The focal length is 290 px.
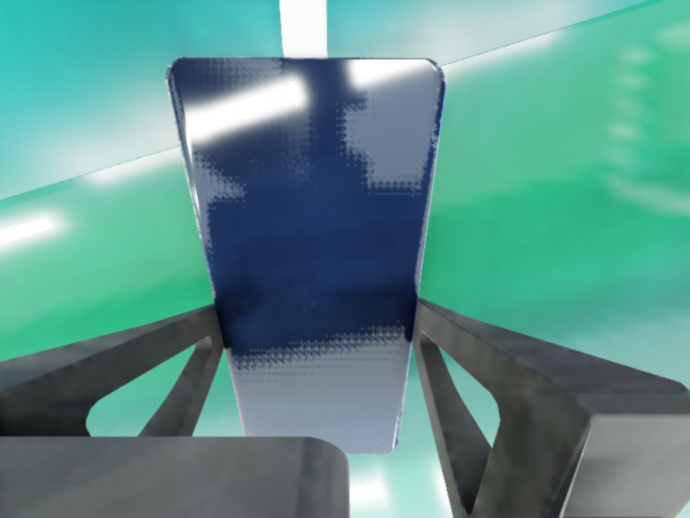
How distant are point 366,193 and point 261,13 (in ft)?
0.277

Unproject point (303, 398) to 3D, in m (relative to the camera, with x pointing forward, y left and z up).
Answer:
(0.124, 0.018, -0.060)

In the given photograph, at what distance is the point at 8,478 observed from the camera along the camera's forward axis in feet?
0.107

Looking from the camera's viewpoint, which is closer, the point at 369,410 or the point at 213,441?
the point at 213,441

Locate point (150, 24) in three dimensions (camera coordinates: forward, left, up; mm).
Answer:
(109, 73, 88)

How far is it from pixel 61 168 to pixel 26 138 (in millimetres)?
16

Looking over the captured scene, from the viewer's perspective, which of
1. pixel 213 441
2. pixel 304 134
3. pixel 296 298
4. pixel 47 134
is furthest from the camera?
pixel 47 134

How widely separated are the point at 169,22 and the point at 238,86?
0.224ft

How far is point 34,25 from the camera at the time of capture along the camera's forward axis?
0.356 ft

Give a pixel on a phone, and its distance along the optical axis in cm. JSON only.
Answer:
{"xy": [303, 201], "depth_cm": 8.8}

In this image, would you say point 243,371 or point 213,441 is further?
point 243,371

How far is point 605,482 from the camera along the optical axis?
1.57 inches

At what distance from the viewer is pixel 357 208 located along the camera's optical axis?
0.088 meters

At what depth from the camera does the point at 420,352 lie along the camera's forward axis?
10.0cm

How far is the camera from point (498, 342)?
0.191 feet

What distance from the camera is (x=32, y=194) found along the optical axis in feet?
0.439

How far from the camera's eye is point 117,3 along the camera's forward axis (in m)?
0.106

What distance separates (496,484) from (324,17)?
0.356ft
